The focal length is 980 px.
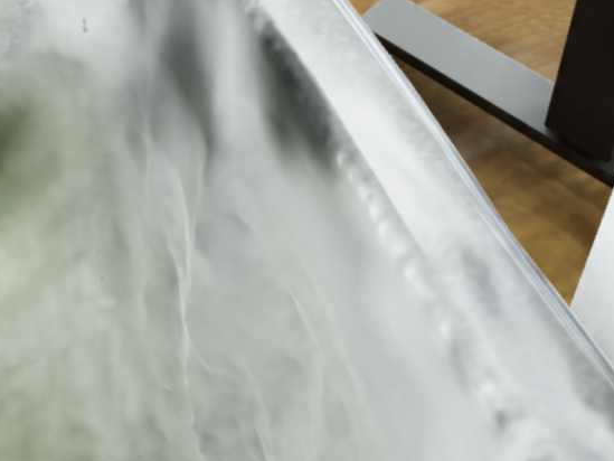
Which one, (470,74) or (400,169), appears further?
(470,74)

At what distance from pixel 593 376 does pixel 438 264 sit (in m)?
0.042

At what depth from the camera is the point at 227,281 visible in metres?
0.383

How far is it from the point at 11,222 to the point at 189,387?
0.123 m

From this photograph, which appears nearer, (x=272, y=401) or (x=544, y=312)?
(x=544, y=312)

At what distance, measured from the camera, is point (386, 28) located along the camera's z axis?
117.7 cm

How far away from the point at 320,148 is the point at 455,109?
0.941m

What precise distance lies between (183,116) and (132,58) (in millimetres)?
57

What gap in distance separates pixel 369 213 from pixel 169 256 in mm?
218

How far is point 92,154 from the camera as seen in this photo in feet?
1.514

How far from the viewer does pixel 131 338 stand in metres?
0.540

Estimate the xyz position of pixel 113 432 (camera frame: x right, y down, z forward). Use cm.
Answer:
(-12.1, 12.6, 60.2)

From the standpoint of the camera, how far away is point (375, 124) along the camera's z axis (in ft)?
0.857

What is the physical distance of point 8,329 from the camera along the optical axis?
20.71 inches

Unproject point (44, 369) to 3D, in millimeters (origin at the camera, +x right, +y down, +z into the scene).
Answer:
(-153, 81, 560)

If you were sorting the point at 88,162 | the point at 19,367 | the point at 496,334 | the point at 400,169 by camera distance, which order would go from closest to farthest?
1. the point at 496,334
2. the point at 400,169
3. the point at 88,162
4. the point at 19,367

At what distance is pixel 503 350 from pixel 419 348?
2.4 centimetres

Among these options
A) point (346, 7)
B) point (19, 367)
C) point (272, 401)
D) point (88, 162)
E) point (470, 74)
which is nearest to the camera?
point (346, 7)

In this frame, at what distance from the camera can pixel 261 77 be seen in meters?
0.294

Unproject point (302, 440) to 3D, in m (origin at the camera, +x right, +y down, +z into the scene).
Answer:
(-0.002, 0.083, 0.388)

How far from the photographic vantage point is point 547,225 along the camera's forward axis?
108.5 cm

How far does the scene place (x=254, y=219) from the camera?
33.3 centimetres
